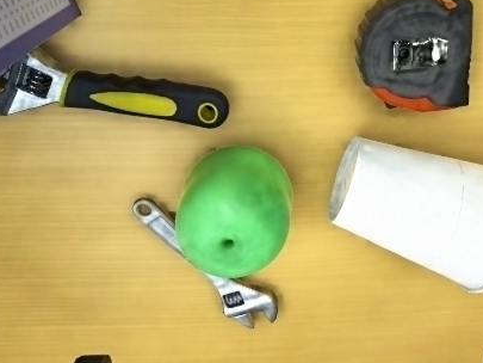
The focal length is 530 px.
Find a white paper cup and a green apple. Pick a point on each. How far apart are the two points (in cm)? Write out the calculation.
White paper cup: at (418, 197), depth ≈ 32.9 cm
Green apple: at (216, 216), depth ≈ 32.5 cm
Difference in the image plane ≈ 12.5 cm
Depth difference = 32.9 - 32.5 = 0.4 cm
Total distance = √(difference in the image plane² + depth difference²) = √(12.5² + 0.4²) = 12.5 cm
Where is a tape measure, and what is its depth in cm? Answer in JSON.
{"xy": [400, 59], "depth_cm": 32.2}
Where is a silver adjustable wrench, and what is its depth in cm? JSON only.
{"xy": [264, 299], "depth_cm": 42.4}
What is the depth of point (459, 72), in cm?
33.0
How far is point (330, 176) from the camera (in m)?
0.393
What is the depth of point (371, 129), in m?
0.379
